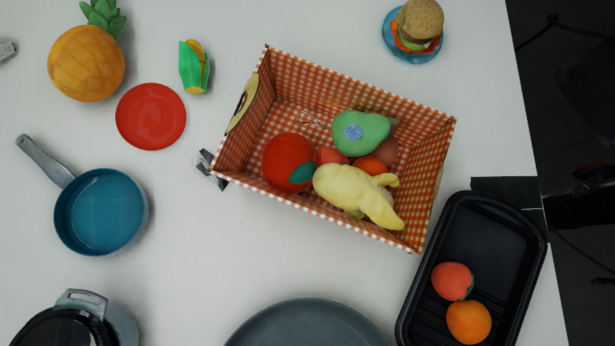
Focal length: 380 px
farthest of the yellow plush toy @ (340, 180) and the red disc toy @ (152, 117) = The red disc toy.
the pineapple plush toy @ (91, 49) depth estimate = 0.487 m.
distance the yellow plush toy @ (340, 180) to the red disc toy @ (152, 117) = 0.290 m.
